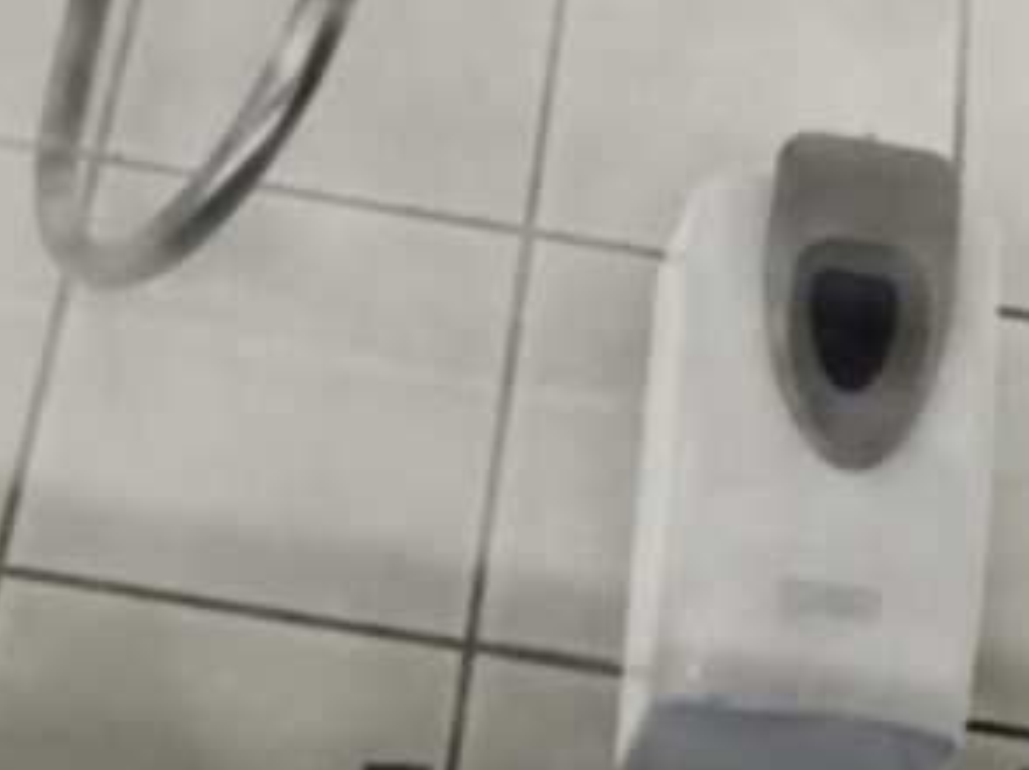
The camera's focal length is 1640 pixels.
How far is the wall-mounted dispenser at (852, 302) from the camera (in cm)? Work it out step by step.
Actual size ≈ 7.7 cm
Opposite edges: (763, 298), (955, 307)
Size in the image = √((955 - 763)² + (307 - 298)²) = 192 px
Distance from the camera = focal length · actual size / size in the image = 1640 · 7.7 / 192 = 65.8 cm
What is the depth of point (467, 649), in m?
0.698
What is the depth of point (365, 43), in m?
0.791
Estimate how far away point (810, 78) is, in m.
0.807
